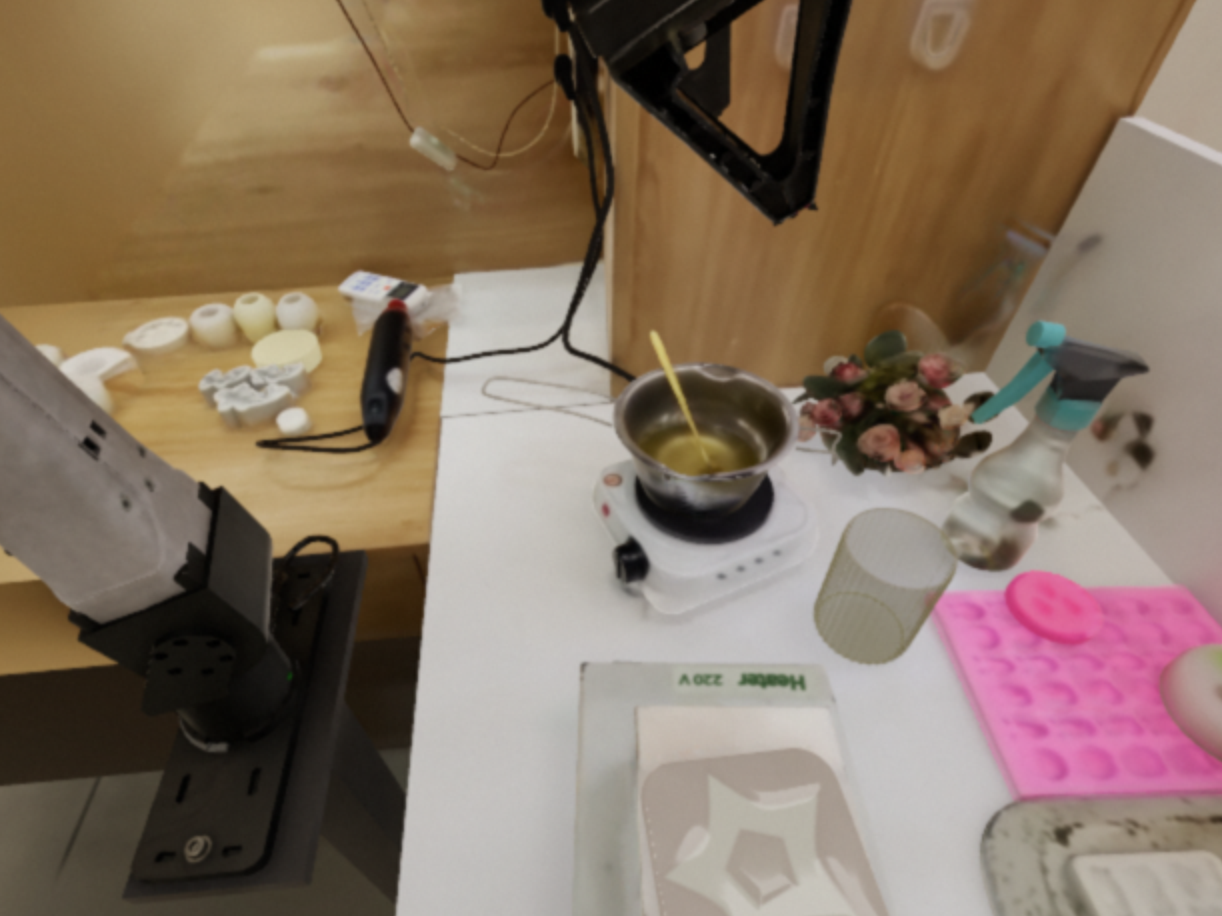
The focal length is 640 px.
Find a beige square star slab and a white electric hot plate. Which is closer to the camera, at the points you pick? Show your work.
Beige square star slab: pixel (739, 885), depth ~ 22.0 cm
White electric hot plate: pixel (669, 561), depth ~ 43.0 cm
Depths: 22.0 < 43.0
Answer: beige square star slab
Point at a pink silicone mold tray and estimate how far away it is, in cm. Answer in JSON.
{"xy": [1037, 693], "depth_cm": 39.4}
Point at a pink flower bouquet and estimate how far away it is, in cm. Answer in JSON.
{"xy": [867, 409], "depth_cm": 52.1}
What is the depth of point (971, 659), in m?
0.412
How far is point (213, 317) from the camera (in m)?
0.708
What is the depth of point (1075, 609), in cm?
42.5
